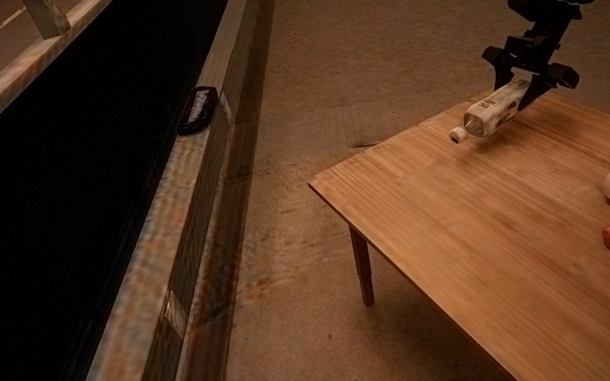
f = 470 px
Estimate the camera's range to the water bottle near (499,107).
91.0 centimeters

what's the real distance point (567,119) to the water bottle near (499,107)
19.8 centimeters

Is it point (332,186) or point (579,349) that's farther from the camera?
point (332,186)

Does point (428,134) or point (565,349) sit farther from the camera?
point (428,134)

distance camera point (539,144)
95.0 centimeters

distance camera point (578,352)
61.1 centimeters

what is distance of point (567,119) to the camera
99.6 centimeters

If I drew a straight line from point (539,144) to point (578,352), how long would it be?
47.1 centimeters

